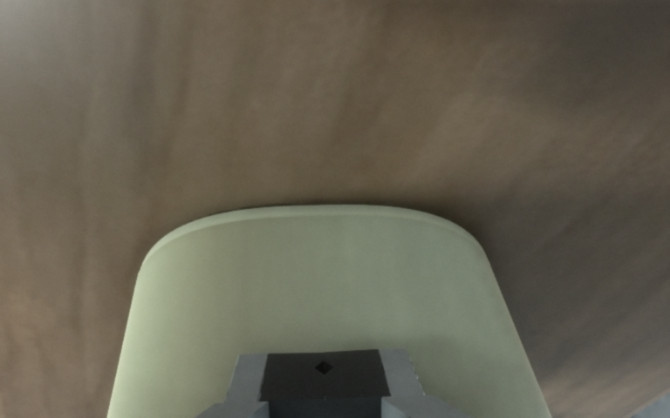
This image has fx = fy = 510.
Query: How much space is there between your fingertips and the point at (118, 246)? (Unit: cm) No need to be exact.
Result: The fingertips are 11cm from the point at (118, 246).
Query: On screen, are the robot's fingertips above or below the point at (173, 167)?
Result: The robot's fingertips appear below the point at (173, 167) in the photo.
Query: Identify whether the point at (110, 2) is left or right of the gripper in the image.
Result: left
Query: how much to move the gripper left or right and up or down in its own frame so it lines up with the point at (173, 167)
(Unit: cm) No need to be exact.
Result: The gripper should go 4cm to the left and 3cm up.
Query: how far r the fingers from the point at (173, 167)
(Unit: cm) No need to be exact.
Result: 9cm from the fingertips.
